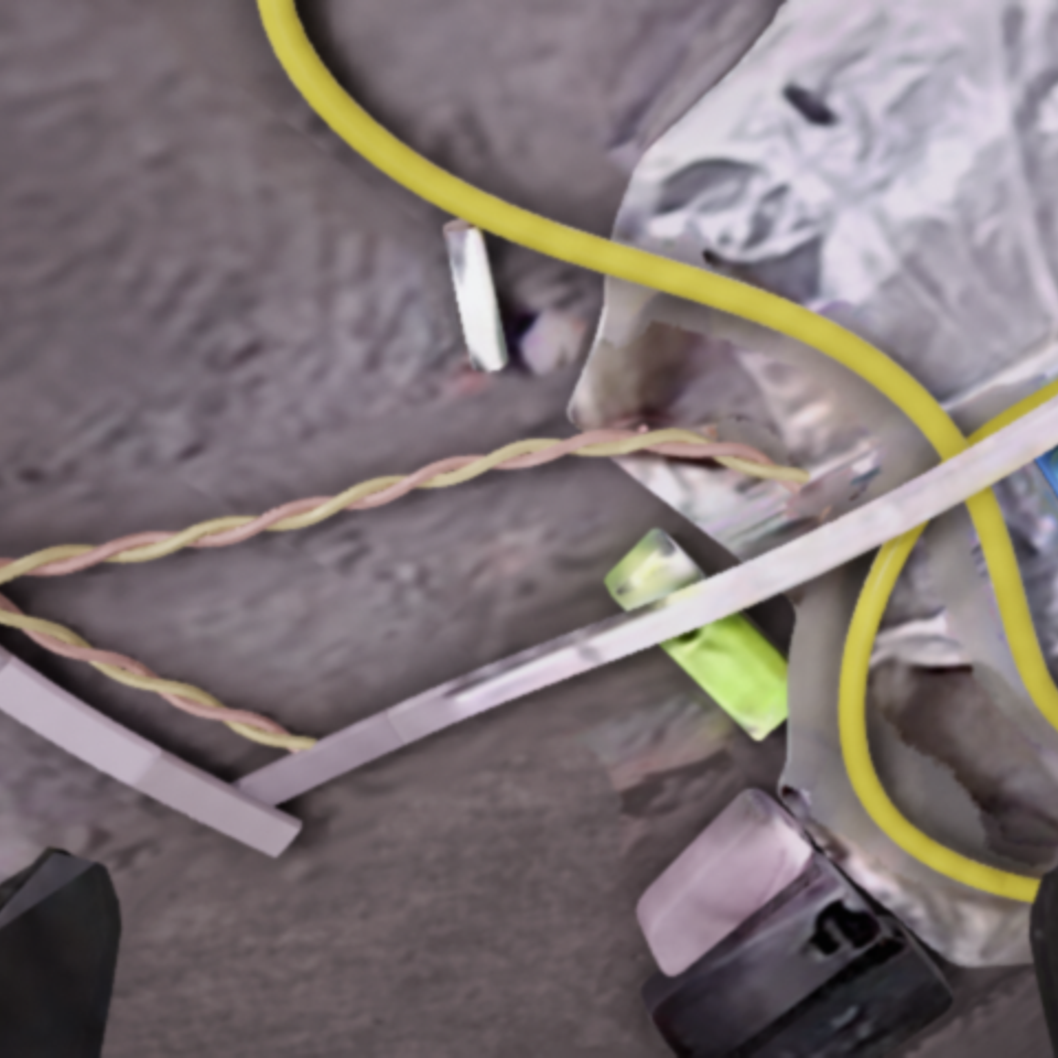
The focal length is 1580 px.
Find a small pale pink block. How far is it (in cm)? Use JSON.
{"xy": [728, 884], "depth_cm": 45.4}
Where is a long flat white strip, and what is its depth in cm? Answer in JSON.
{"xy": [1001, 452], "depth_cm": 38.4}
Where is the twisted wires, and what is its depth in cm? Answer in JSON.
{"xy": [768, 468], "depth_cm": 38.9}
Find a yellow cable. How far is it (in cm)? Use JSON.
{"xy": [860, 642], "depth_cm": 40.8}
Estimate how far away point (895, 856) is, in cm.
44.8
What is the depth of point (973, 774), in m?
0.446
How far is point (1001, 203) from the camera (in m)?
0.377
